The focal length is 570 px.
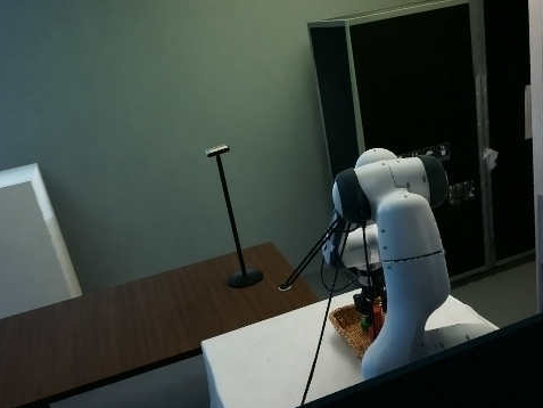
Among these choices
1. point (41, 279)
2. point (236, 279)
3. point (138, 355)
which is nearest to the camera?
point (138, 355)

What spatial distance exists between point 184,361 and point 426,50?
2.093m

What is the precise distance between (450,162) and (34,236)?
218.3 cm

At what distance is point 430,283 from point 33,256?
96.20 inches

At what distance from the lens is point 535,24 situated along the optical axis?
2043 millimetres

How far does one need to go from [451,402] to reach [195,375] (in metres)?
2.597

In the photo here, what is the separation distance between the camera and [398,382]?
1.880 ft

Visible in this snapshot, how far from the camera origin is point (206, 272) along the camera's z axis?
2.472 meters

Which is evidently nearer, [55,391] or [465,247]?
[55,391]

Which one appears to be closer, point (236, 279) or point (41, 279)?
point (236, 279)

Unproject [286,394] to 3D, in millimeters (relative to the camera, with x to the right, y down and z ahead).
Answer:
(41, 521, 1553)

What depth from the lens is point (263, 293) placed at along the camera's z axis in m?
2.195

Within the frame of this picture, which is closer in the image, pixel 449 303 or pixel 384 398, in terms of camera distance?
pixel 384 398

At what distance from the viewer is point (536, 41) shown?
81.02 inches

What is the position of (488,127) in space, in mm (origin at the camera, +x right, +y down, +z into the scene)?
(1198, -424, 3101)

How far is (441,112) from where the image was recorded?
299.2cm

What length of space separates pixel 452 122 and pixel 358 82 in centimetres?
60.6

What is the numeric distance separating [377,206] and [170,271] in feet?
5.547

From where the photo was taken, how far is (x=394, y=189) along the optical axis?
1.030 meters

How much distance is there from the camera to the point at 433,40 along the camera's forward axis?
2.871 meters

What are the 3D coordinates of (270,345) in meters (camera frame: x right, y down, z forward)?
(-0.003, 0.446, 1.795)

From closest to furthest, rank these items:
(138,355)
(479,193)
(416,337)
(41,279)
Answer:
(416,337)
(138,355)
(41,279)
(479,193)

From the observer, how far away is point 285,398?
1.540m
